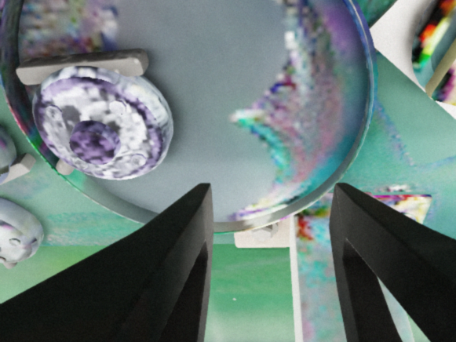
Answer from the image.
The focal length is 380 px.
Operator: What's the distance between the gripper's fingertips and point (5, 88) in metres? Round it.
Robot: About 0.11 meters.
